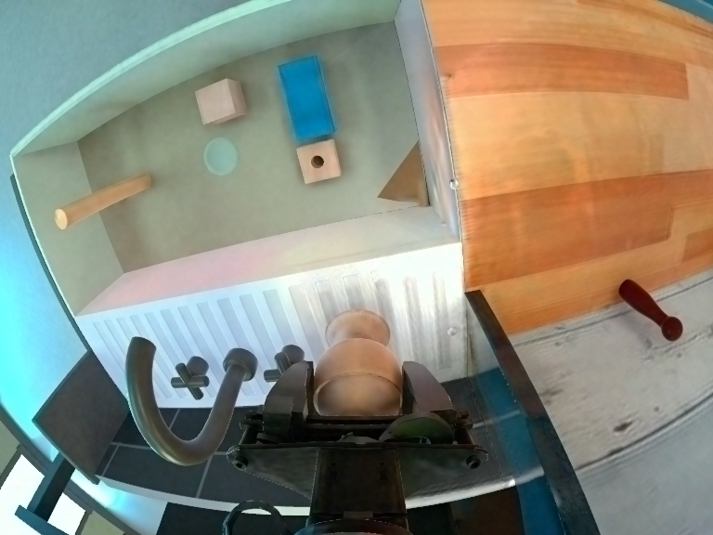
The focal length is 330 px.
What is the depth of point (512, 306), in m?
0.21
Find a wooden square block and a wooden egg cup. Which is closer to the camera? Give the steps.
Wooden square block: pixel (309, 152), depth: about 24.4 cm
Wooden egg cup: pixel (359, 341), depth: about 16.9 cm
Depths: 16.9 < 24.4
Closer: wooden egg cup
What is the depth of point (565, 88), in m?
0.15
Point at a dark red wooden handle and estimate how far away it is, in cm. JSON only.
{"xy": [627, 289], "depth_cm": 19.9}
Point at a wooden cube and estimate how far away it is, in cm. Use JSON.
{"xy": [217, 108], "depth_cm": 21.3}
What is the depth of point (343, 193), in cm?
27.4
